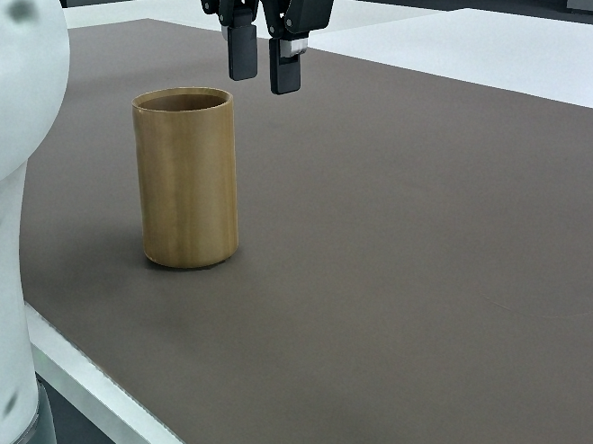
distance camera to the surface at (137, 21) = 178 cm.
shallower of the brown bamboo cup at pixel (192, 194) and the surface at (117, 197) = The brown bamboo cup at pixel (192, 194).
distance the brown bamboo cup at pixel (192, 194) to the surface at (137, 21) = 130 cm.
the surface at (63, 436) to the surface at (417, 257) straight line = 117 cm.
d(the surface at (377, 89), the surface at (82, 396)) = 79 cm.
